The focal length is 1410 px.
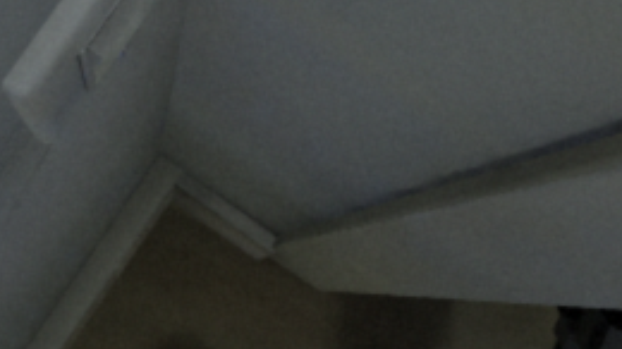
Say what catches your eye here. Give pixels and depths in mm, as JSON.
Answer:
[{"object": "light switch", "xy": [125, 10], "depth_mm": 347}]

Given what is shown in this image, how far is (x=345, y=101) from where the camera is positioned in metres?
0.604

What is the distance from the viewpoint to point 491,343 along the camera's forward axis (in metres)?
1.557

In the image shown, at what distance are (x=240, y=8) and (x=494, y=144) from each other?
0.120 meters

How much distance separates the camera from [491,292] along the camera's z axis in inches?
29.83

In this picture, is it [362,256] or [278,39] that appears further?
[362,256]

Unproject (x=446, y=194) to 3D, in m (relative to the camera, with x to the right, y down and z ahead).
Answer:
(0.060, 0.009, 0.623)

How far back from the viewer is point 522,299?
714 millimetres

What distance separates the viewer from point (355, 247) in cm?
95.3

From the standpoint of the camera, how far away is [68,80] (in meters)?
0.354

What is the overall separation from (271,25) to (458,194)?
110mm

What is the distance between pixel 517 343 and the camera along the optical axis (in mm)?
1560

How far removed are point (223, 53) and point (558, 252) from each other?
208 millimetres

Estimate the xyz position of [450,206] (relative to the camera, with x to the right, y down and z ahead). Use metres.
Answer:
(0.060, 0.014, 0.601)

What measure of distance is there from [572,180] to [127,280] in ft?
3.685

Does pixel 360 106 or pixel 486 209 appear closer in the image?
pixel 486 209

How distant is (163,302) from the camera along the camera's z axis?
1518 mm
